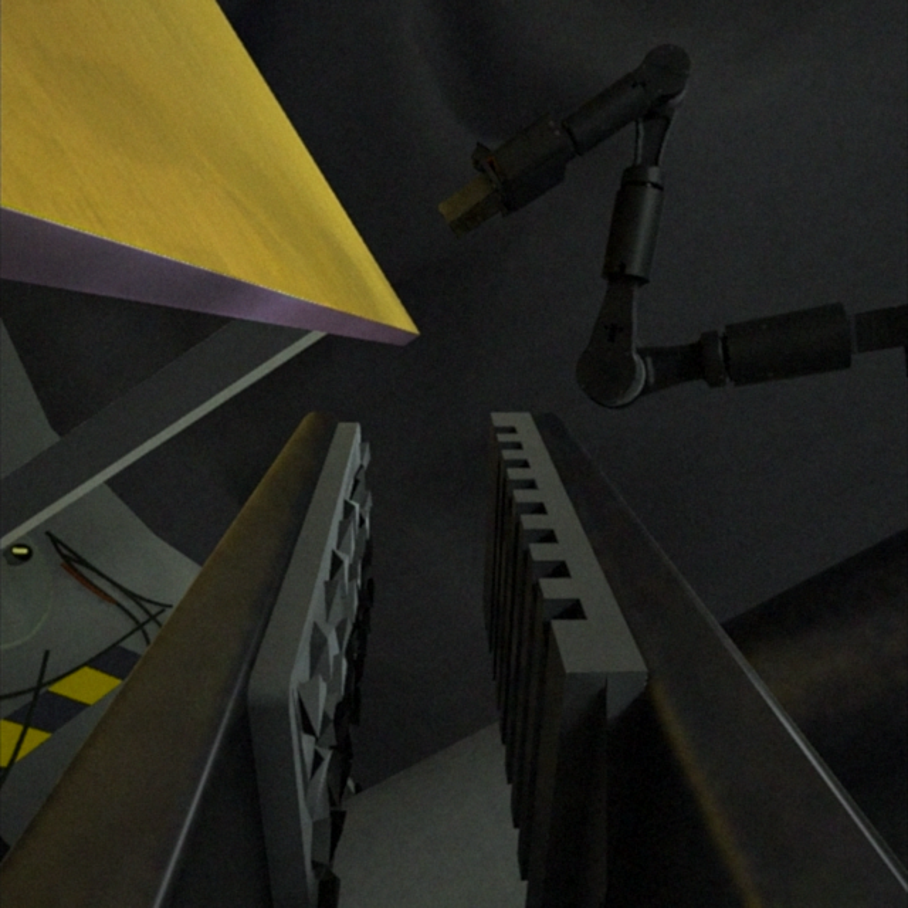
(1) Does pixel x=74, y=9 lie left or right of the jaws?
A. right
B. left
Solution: B
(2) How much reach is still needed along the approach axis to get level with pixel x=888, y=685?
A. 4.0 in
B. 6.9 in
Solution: B
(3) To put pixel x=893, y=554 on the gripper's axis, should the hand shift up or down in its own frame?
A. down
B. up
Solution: A
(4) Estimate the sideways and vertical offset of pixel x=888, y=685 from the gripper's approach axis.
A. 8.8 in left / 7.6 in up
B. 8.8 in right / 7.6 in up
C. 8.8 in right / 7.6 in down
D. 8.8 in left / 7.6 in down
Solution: C
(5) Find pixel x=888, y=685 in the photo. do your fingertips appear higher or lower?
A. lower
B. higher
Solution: B
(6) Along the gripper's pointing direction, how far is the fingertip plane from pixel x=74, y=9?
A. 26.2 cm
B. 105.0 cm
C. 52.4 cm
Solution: A
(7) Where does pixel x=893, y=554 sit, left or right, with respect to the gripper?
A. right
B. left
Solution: A
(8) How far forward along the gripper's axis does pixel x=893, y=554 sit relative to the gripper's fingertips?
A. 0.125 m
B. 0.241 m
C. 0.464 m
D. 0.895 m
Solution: B
